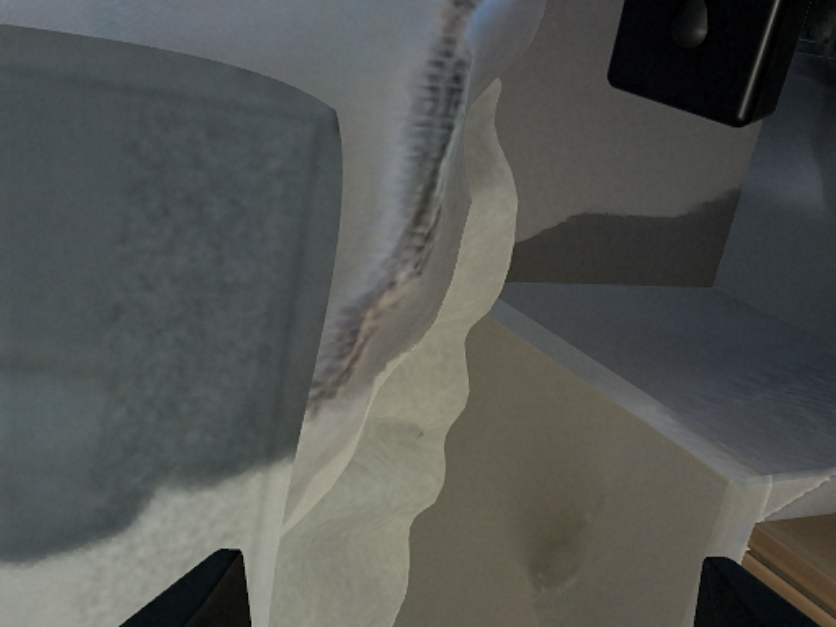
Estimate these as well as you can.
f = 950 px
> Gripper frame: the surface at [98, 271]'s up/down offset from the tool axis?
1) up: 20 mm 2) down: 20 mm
1) up: 20 mm
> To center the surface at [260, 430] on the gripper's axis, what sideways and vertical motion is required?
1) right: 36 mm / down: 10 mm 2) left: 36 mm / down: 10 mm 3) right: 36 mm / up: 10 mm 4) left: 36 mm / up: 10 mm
2) left: 36 mm / down: 10 mm
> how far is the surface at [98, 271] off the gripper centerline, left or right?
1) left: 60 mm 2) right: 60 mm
1) left: 60 mm
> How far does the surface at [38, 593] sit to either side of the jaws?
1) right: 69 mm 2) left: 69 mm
2) left: 69 mm
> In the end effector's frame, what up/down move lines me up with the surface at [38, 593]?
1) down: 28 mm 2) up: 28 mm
1) down: 28 mm
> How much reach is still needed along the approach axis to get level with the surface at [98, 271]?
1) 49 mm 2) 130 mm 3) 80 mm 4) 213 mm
1) 49 mm
